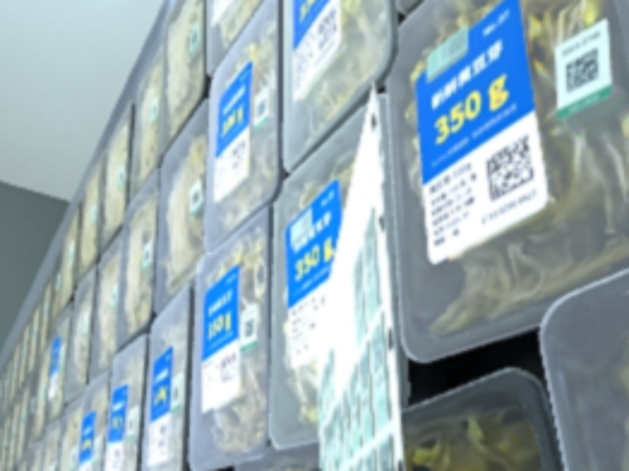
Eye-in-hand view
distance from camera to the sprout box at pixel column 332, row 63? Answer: 0.357 meters
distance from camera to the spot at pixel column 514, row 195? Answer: 0.206 meters
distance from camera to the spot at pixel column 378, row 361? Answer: 0.120 meters
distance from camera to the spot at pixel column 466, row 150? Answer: 0.236 meters
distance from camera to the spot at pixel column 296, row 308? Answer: 0.326 meters
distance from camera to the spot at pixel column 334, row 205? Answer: 0.322 meters
